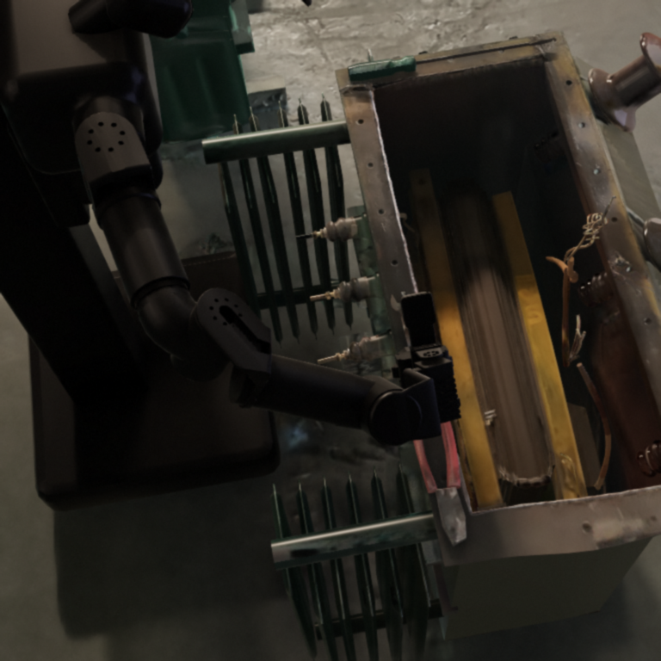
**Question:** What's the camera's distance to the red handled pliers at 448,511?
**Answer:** 1.71 meters

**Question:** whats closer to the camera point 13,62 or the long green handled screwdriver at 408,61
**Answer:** Point 13,62

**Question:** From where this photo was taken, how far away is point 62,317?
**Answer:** 2.28 meters

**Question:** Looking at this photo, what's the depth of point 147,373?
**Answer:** 2.70 meters

